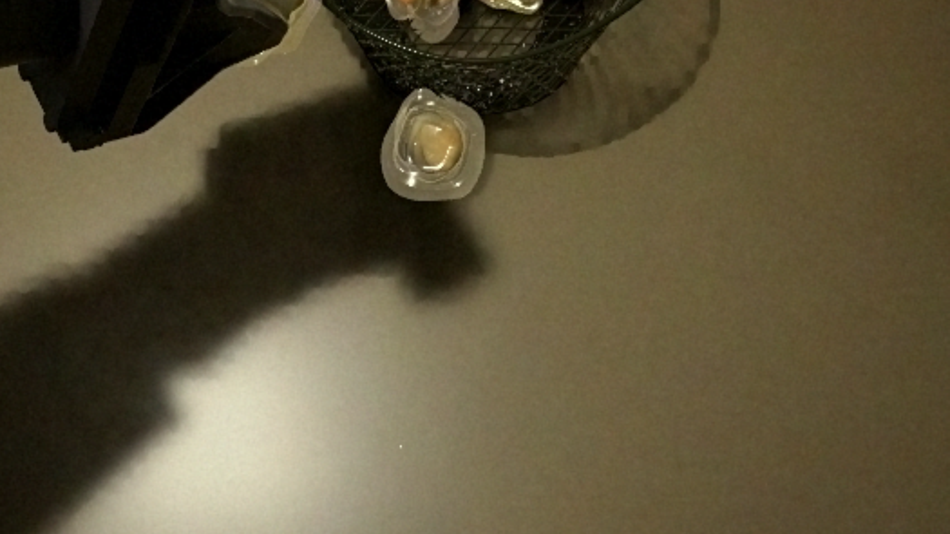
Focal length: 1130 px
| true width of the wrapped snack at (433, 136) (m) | 0.048 |
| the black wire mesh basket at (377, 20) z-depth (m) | 0.576 |
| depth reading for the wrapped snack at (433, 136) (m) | 0.526 |
